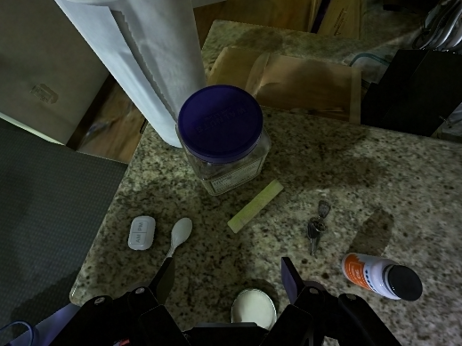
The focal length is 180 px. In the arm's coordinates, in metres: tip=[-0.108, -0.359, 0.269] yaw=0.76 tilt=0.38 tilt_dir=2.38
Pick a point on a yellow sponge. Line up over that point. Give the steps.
Yellow sponge: pixel (261, 203)
Going straight down, the gripper lands at: (231, 244)
Error right in the picture ≈ 0.052 m
Error up in the picture ≈ 0.068 m
Picture right, in the arm's axes = (cos(yaw), sin(yaw)) = (cos(0.76), sin(0.76)) = (0.725, 0.689)
Picture up, in the arm's axes = (-sin(yaw), cos(yaw)) = (-0.689, 0.725)
Move = error right * picture right + error up * picture up = 0.052 * (0.725, 0.689) + 0.068 * (-0.689, 0.725) = (-0.009, 0.085) m
Goal = tip + move = (-0.108, -0.359) + (-0.009, 0.085) = (-0.117, -0.274) m
Distance to move = sqrt((-0.009)^2 + 0.085^2) = 0.085 m
Already lined up (within 0.02 m)? 0.085 >= 0.02, so no
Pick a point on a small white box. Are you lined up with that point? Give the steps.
Small white box: pixel (138, 229)
Going straight down, the gripper lands at: (231, 244)
Error right in the picture ≈ -0.173 m
Error up in the picture ≈ 0.027 m
Picture right, in the arm's axes = (cos(yaw), sin(yaw)) = (cos(0.76), sin(0.76)) = (0.725, 0.689)
Picture up, in the arm's axes = (-sin(yaw), cos(yaw)) = (-0.689, 0.725)
Move = error right * picture right + error up * picture up = -0.173 * (0.725, 0.689) + 0.027 * (-0.689, 0.725) = (-0.144, -0.100) m
Goal = tip + move = (-0.108, -0.359) + (-0.144, -0.100) = (-0.252, -0.459) m
Distance to move = sqrt((-0.144)^2 + (-0.100)^2) = 0.175 m
Lined up (within 0.02 m)? 0.175 >= 0.02, so no
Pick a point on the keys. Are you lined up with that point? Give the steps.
Keys: pixel (319, 231)
Going straight down, the gripper lands at: (231, 244)
Error right in the picture ≈ 0.164 m
Error up in the picture ≈ 0.023 m
Picture right, in the arm's axes = (cos(yaw), sin(yaw)) = (cos(0.76), sin(0.76)) = (0.725, 0.689)
Picture up, in the arm's axes = (-sin(yaw), cos(yaw)) = (-0.689, 0.725)
Move = error right * picture right + error up * picture up = 0.164 * (0.725, 0.689) + 0.023 * (-0.689, 0.725) = (0.103, 0.130) m
Goal = tip + move = (-0.108, -0.359) + (0.103, 0.130) = (-0.005, -0.229) m
Distance to move = sqrt(0.103^2 + 0.130^2) = 0.166 m
Lined up (within 0.02 m)? 0.166 >= 0.02, so no
